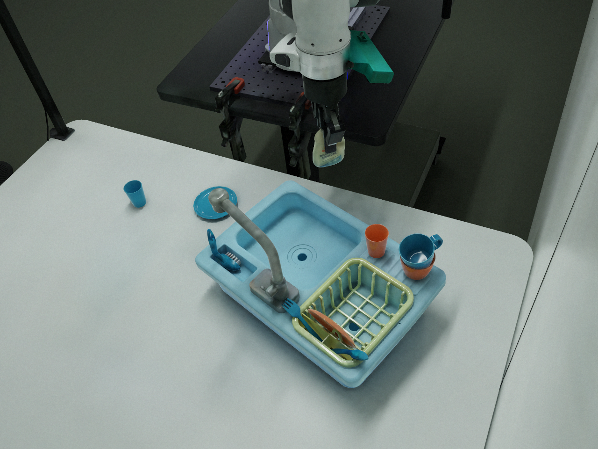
Measure how far the orange plate near (322, 321) and the orange cup near (419, 274) are from each other.

0.18 metres.

How far apart are the small blue cup near (134, 194) and point (406, 50) in real space, point to point?

0.74 metres.

What's the distance between the grey toy faucet near (274, 285) and point (425, 130)?

1.30 metres.

Answer this for the image: the small blue cup near (134, 194) closer to the camera than the yellow-green dish rack near (333, 341)? (yes/no)

No.

Which is closer to the camera if you compare point (419, 15) and the orange cup near (419, 274)?

The orange cup near (419, 274).

Tell me the distance from the viewpoint to the orange tumbler near (378, 239).

1.00 metres.

